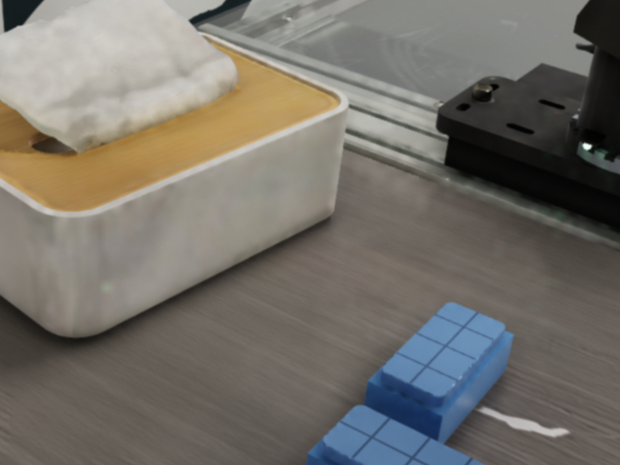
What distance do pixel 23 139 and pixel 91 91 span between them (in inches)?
1.50

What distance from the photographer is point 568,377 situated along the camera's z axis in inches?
17.49

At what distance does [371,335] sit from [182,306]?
8.4 centimetres

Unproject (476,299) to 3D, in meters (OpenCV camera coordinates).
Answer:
(0.076, 0.031, 0.488)

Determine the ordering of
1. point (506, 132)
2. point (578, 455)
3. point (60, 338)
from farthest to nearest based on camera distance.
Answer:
point (506, 132) > point (60, 338) > point (578, 455)

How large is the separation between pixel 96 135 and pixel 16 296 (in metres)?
0.077

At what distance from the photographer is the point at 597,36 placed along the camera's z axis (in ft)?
1.671

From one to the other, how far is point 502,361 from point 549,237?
125mm

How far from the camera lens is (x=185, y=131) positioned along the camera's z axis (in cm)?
47.5

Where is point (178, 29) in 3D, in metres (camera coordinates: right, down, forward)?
(-0.064, -0.099, 0.517)

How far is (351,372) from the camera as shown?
43.4 centimetres

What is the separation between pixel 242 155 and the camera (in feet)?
1.502

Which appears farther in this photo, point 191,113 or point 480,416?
point 191,113

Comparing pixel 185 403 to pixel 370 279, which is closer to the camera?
pixel 185 403

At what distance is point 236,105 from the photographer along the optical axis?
0.502 metres

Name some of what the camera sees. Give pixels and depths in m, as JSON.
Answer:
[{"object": "blue toy brick", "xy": [372, 459], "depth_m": 0.356}]

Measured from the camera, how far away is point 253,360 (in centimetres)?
43.5

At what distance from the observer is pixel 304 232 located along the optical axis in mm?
525
